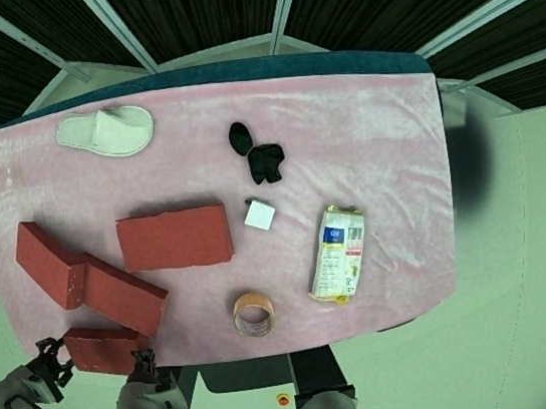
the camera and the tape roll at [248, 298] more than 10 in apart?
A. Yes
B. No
A.
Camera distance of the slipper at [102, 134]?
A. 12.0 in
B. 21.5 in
B.
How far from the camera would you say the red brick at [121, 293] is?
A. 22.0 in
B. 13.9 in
A.
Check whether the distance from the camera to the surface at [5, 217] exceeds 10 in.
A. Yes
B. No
A.
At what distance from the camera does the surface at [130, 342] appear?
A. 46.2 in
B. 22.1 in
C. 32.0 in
B.
